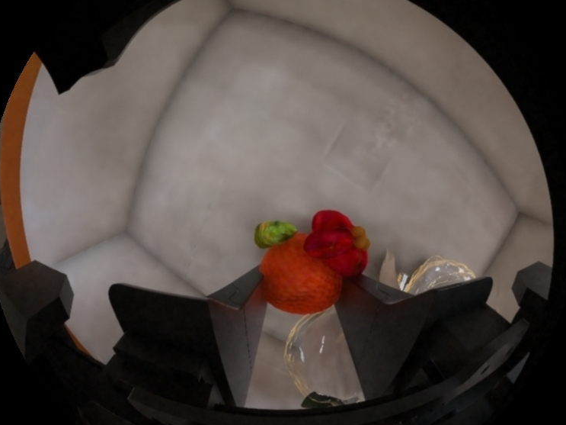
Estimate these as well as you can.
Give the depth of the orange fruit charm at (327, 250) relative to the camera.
7.3 cm
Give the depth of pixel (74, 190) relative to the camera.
7.5 cm
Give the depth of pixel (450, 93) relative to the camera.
7.0 cm
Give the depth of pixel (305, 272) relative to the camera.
7.5 cm
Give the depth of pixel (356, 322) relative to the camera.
6.8 cm
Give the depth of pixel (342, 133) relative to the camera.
10.6 cm
